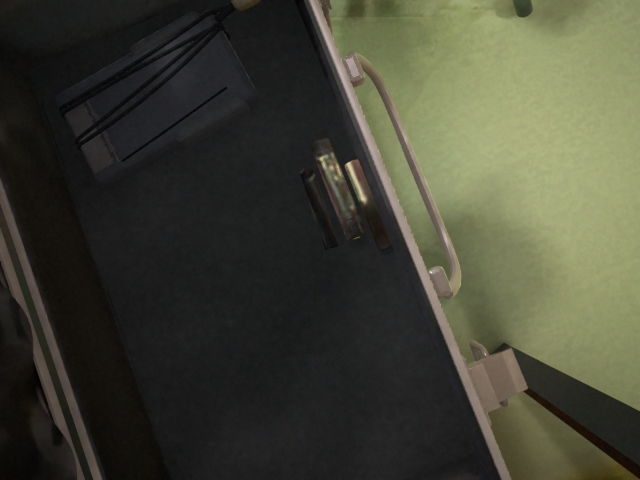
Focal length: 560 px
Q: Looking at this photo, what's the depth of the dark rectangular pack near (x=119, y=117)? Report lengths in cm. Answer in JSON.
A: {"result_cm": 26.9}
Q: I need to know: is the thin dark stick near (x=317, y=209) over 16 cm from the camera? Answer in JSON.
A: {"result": true}
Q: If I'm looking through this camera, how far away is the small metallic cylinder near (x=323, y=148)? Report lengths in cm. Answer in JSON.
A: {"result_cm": 26.8}
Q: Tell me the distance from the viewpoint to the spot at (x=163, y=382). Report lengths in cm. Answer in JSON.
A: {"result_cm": 27.5}
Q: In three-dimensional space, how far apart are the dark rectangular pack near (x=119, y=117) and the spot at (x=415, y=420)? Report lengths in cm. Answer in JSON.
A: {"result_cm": 20.1}
